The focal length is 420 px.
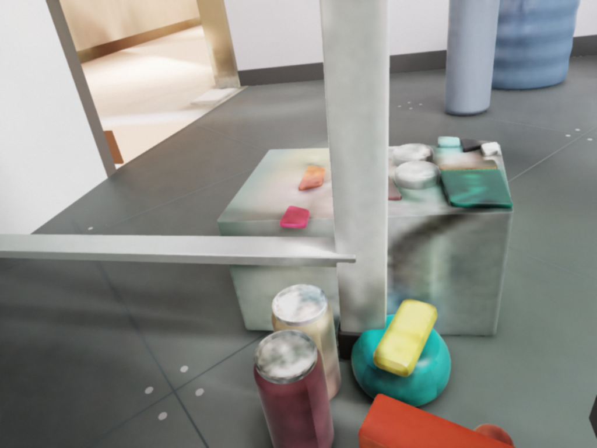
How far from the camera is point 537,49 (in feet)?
4.002

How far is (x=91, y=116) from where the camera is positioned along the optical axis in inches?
42.05

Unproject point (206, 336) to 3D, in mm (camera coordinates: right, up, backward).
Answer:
(-123, -151, -559)

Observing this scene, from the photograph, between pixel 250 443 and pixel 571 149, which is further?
pixel 571 149

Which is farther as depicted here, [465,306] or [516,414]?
[465,306]

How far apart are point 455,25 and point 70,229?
3.408 ft

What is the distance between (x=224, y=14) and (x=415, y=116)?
1003 millimetres

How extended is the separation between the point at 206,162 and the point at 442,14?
1.108 meters

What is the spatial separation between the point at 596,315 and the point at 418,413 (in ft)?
1.091

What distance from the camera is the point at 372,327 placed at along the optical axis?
0.460m

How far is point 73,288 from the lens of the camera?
0.699 metres

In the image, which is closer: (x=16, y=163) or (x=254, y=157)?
(x=16, y=163)

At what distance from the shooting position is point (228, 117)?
1.481 meters

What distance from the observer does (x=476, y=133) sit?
104.0 cm

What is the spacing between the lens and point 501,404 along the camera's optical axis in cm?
42.0

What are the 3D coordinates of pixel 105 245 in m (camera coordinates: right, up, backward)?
(-0.228, -0.026, -0.492)

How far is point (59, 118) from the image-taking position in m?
0.971
